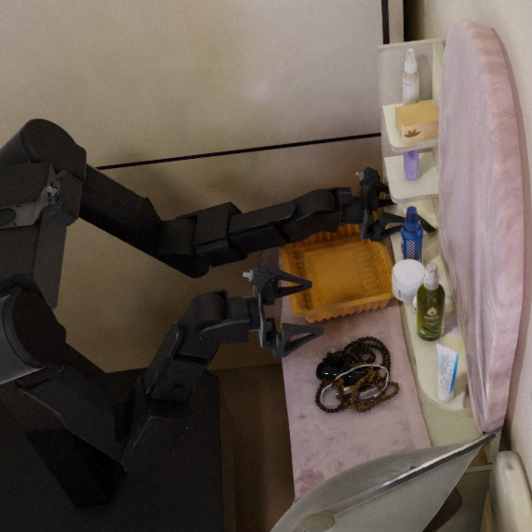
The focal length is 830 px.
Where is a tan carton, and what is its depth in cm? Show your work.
Position in the image: (417, 117)
Edges: (413, 103), (421, 141)
Size in pixels = √((421 - 413)² + (141 - 103)²) = 39 px
Actual size ≈ 6.8 cm
Depth = focal length · actual size / size in pixels = 830 · 6.8 / 39 = 144.7 cm
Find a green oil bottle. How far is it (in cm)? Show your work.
Position in the image: (428, 302)
Edges: (416, 307), (444, 307)
Size in pixels = 444 - 416 = 28 px
Actual size ≈ 4.6 cm
Depth = focal length · actual size / size in pixels = 830 · 4.6 / 28 = 136.4 cm
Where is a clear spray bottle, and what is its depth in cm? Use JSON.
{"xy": [407, 97], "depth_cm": 145.3}
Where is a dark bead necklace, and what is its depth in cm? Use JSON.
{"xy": [354, 351], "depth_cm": 157.5}
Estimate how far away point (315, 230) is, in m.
1.622
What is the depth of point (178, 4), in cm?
155.9
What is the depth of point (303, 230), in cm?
161.7
